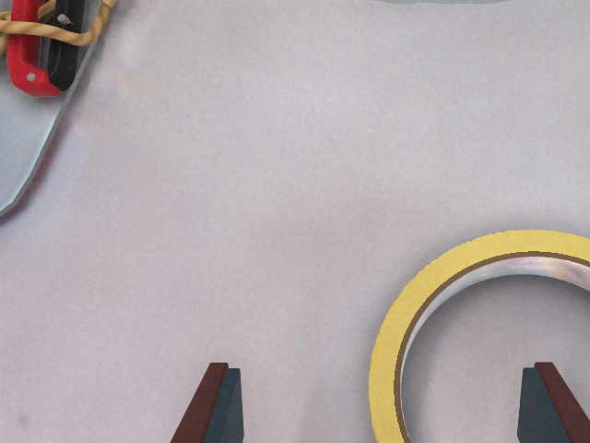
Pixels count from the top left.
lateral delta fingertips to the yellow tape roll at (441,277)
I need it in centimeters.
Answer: right by 1.8 centimeters
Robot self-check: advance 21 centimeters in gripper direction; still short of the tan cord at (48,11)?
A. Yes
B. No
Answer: B. No
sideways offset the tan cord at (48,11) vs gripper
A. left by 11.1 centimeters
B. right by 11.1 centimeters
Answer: A. left by 11.1 centimeters
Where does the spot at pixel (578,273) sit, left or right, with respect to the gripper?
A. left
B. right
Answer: B. right
